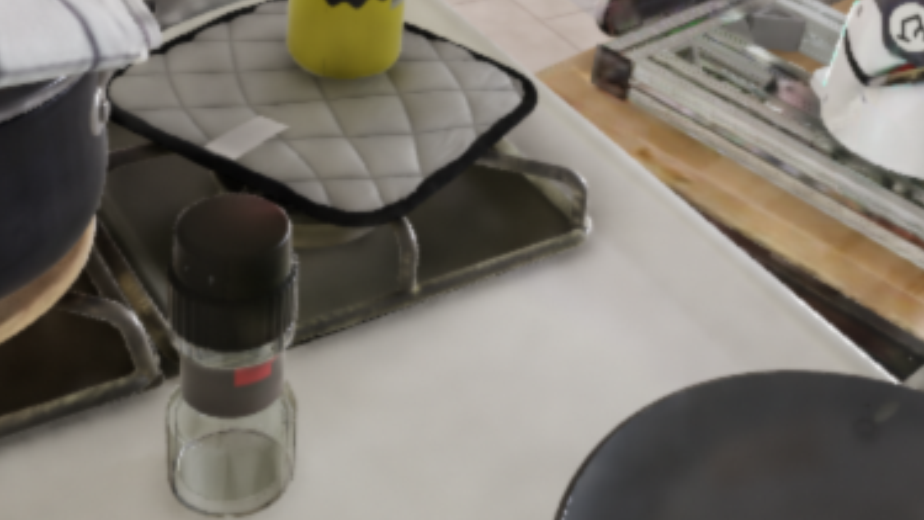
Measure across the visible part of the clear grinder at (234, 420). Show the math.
Physical size ≈ 4.5 cm
Opposite edges: (165, 422), (295, 419)
Size in pixels = √((295 − 165)² + (422 − 419)²) = 130 px
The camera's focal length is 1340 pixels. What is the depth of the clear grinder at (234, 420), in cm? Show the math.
Distance = focal length × physical size / size in pixels = 1340 × 4.5 / 130 = 46.4 cm
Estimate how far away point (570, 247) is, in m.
0.650
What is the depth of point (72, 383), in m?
0.544
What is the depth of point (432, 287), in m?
0.604
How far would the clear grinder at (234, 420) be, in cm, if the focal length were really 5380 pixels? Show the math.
Distance = focal length × physical size / size in pixels = 5380 × 4.5 / 130 = 186.2 cm
